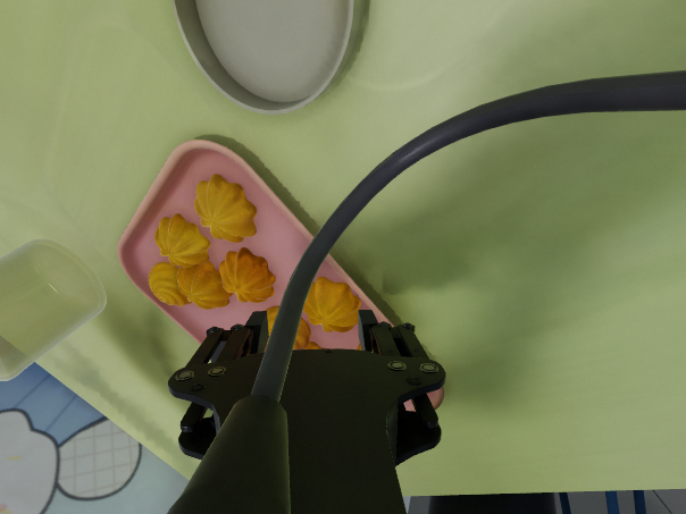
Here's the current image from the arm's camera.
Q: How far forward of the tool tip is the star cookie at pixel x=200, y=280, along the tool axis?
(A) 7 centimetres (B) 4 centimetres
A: A
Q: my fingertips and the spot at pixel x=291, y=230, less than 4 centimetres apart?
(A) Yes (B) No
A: B
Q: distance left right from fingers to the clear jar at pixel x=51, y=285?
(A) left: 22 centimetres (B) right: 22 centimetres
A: A
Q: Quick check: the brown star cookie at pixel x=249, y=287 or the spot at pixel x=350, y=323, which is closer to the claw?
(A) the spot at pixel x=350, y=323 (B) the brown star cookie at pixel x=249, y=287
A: A
